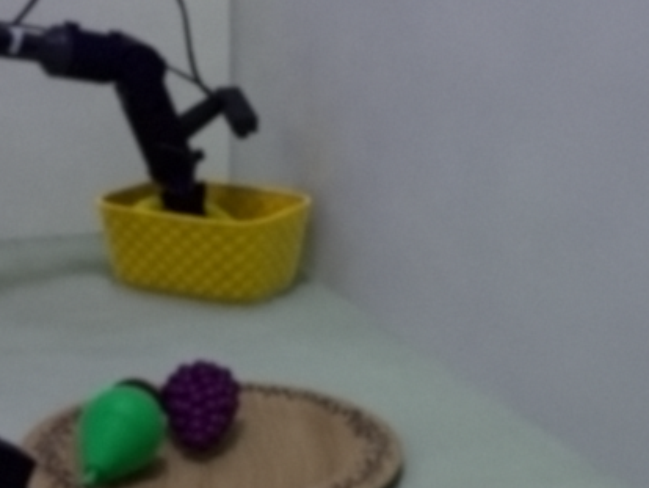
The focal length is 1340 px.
In camera coordinates, the yellow basket at column 193, row 254 has a depth of 1533 millimetres.
The estimated depth of the green pear at column 127, row 430 from the camera is 1059 millimetres.
Taking depth into account, the green pear at column 127, row 430 and the yellow basket at column 193, row 254 are 492 millimetres apart.
